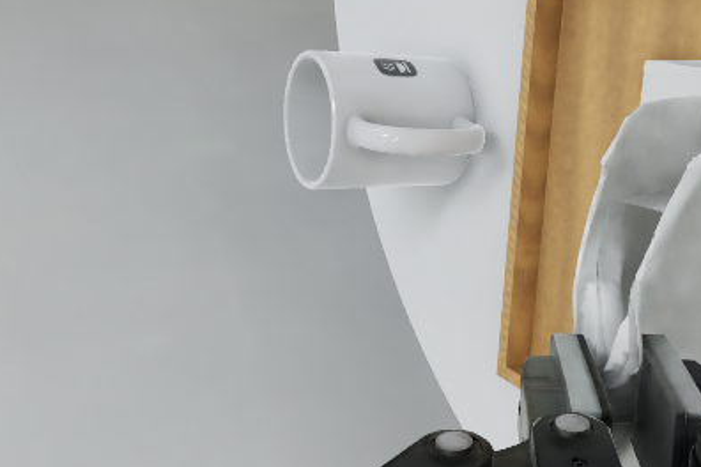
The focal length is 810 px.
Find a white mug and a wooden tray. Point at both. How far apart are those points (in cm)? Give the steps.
White mug: at (418, 103), depth ≈ 47.6 cm
Wooden tray: at (542, 11), depth ≈ 40.6 cm
Difference across the image ≈ 7.4 cm
Depth difference = 47.6 - 40.6 = 7.0 cm
Straight-line distance = √(difference across the image² + depth difference²) = √(7.4² + 7.0²) = 10.2 cm
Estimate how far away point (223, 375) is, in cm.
78.4
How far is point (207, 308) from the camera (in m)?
0.826
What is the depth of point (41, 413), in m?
0.695
